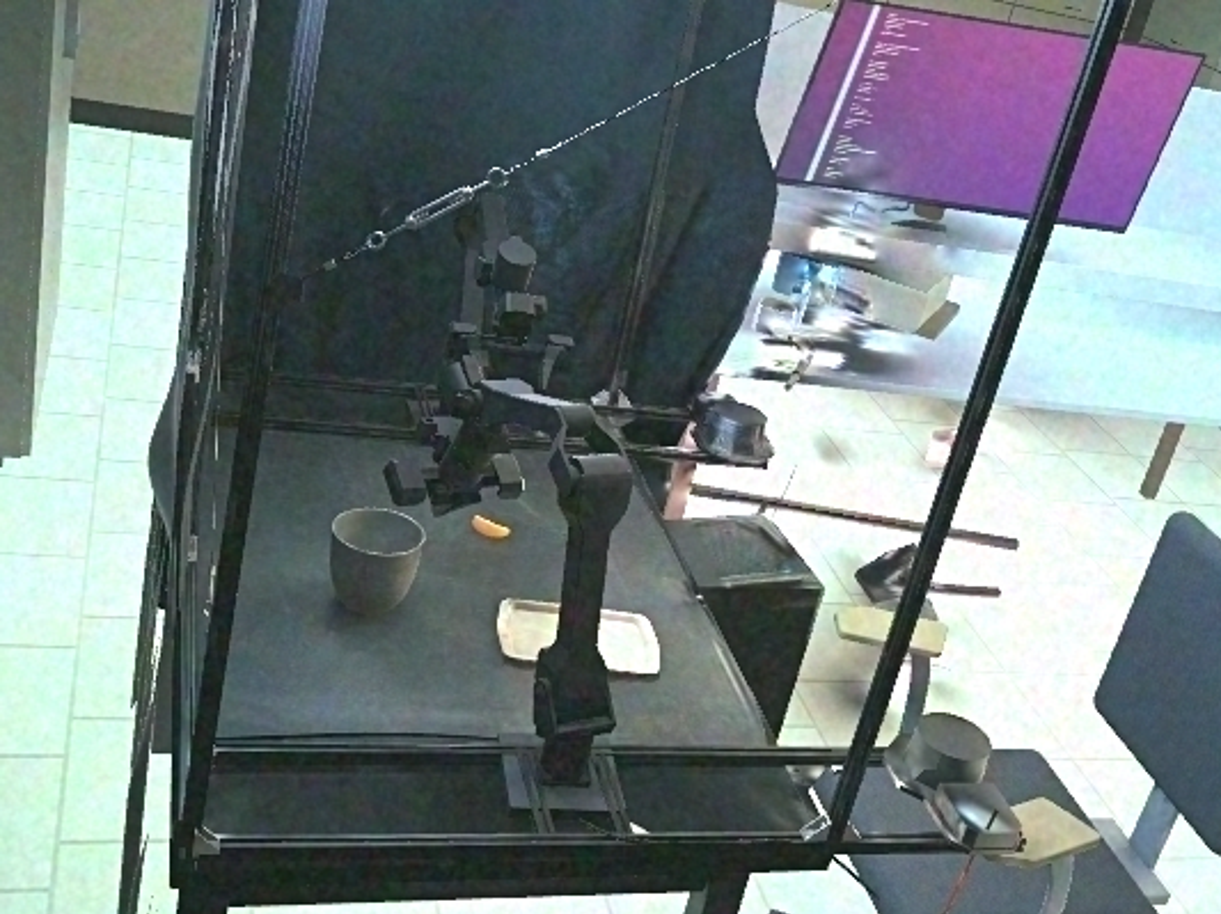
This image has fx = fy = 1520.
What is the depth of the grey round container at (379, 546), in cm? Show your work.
Physical size ≈ 15.0 cm
Opposite edges: (377, 508), (377, 613)
Apparent size = 613 - 508 = 105 px
Depth = focal length * physical size / apparent size = 1520 * 15.0 / 105 = 217.1 cm
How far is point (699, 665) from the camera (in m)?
2.164
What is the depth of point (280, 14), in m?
2.391
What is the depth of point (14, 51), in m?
3.167
